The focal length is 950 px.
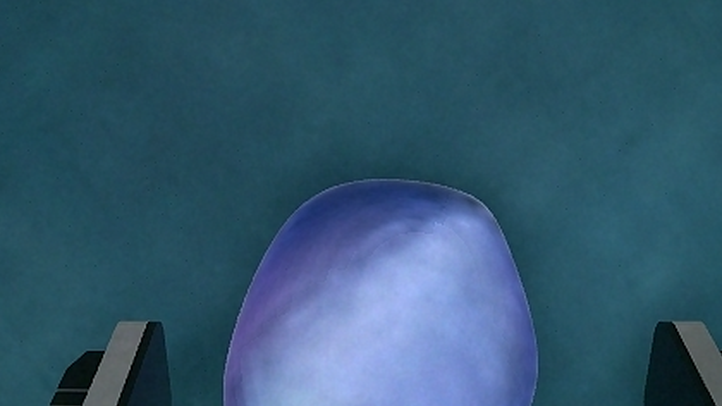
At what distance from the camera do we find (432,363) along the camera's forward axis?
148 millimetres

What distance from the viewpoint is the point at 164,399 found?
166 mm

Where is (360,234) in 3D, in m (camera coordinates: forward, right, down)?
(0.159, 0.000, 0.005)

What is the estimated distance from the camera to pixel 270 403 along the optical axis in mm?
150

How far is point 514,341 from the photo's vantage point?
0.158 m

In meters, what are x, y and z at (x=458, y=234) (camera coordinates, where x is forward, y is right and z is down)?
(0.161, 0.016, 0.005)

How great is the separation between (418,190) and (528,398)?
41mm

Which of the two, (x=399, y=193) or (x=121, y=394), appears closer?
(x=121, y=394)

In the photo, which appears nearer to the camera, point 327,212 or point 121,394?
point 121,394

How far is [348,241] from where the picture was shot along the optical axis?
15.8cm

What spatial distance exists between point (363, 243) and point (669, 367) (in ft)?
0.179

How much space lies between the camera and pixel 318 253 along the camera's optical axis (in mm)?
158

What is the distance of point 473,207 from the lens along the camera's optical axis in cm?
17.1

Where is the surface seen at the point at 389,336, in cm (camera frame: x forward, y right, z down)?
(14.9, 0.4, 2.1)

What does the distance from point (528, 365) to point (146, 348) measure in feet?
0.208

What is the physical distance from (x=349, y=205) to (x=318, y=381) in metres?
0.033

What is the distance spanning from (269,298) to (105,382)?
1.15 inches

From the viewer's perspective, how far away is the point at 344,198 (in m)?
0.168

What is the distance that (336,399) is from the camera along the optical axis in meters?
0.146
